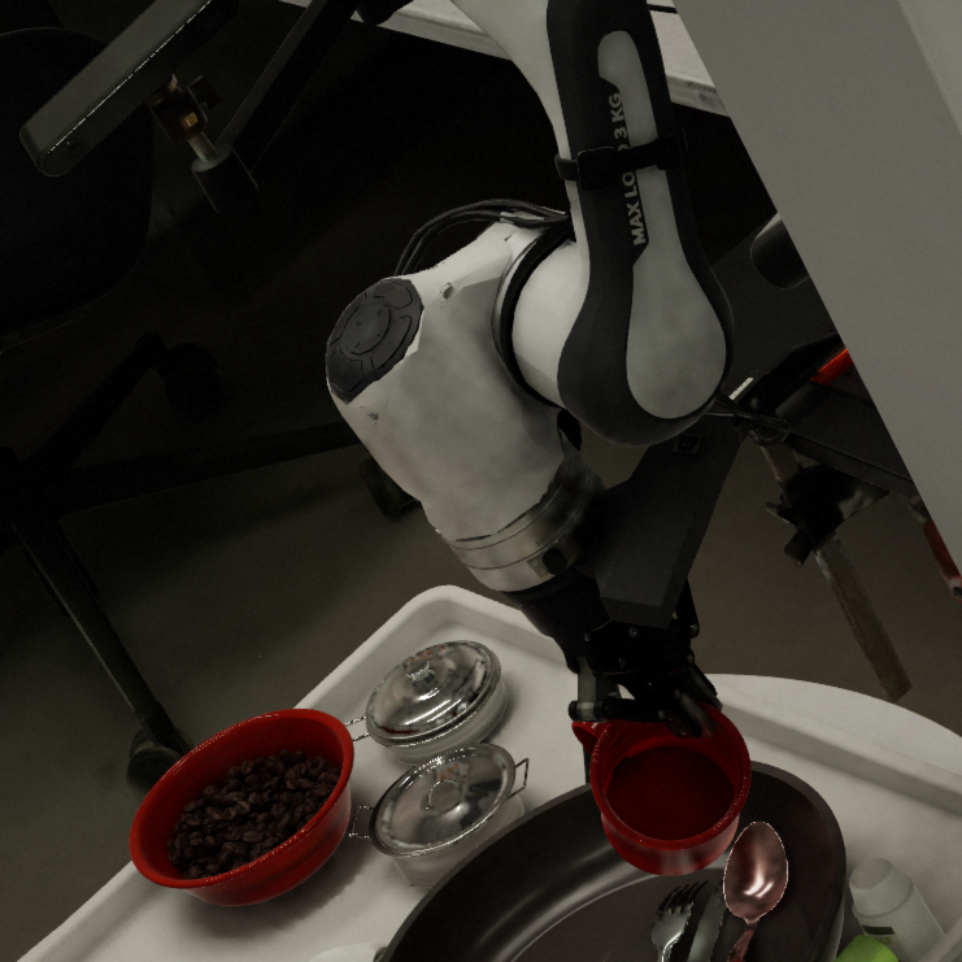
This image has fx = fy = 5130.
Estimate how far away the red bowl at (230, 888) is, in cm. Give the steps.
Real size ~ 15.8 cm
Edges: (149, 881), (353, 745)
Apparent size = sqrt((353 - 149)**2 + (881 - 745)**2) = 245 px
Depth = focal length * real size / apparent size = 5130 * 15.8 / 245 = 330.8 cm
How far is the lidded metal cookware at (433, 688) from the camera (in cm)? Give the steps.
Real size ~ 9.5 cm
Edges: (368, 727), (492, 653)
Apparent size = sqrt((492 - 368)**2 + (727 - 653)**2) = 144 px
Depth = focal length * real size / apparent size = 5130 * 9.5 / 144 = 338.4 cm
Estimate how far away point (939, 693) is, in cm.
444.2
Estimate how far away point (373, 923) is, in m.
3.244
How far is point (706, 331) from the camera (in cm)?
270.2
